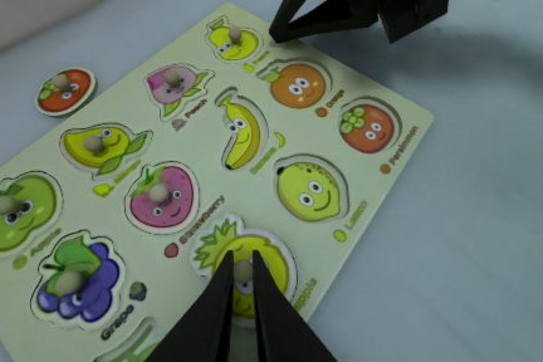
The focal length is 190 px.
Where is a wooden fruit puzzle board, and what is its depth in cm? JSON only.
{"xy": [316, 112], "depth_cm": 15.1}
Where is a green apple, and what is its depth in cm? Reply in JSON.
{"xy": [32, 192], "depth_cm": 13.0}
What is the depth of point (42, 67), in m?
0.178
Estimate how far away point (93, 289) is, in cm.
11.0
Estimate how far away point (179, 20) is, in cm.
19.8
